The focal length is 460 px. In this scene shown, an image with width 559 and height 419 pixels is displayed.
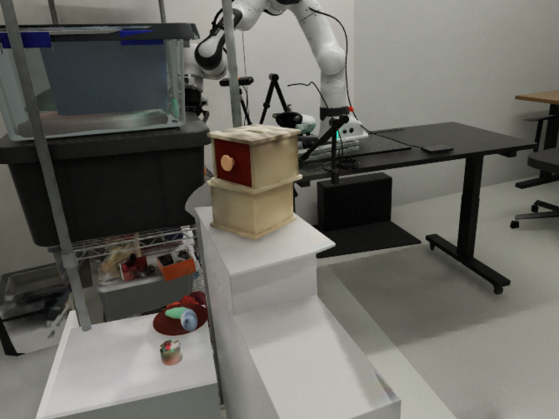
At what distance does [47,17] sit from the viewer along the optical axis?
2.25m

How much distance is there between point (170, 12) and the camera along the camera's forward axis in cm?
244.9

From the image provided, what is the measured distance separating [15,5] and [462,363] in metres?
2.57

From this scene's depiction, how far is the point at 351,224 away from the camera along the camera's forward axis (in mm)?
3103

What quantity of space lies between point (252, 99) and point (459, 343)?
175.9 centimetres

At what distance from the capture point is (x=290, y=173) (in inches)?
43.55

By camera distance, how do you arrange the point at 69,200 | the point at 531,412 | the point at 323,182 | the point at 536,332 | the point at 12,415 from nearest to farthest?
the point at 69,200 < the point at 531,412 < the point at 12,415 < the point at 536,332 < the point at 323,182

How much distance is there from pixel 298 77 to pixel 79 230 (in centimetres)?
188.4

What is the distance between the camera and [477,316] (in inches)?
83.19

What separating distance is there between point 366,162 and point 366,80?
136.5 cm

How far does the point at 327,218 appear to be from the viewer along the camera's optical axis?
9.961ft

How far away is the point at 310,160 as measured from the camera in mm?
1872

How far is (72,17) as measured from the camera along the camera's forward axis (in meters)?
2.29

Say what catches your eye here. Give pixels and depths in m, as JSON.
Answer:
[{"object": "wooden box", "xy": [243, 159], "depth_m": 1.032}, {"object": "clear storage bin", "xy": [73, 75], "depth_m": 1.181}]

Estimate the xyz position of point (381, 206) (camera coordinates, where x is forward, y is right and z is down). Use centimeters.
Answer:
(312.1, 69.9, -2.3)

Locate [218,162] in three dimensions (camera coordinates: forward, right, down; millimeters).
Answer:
(1103, -145, -112)

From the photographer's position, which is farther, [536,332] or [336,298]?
[336,298]

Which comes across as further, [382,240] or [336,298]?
[382,240]
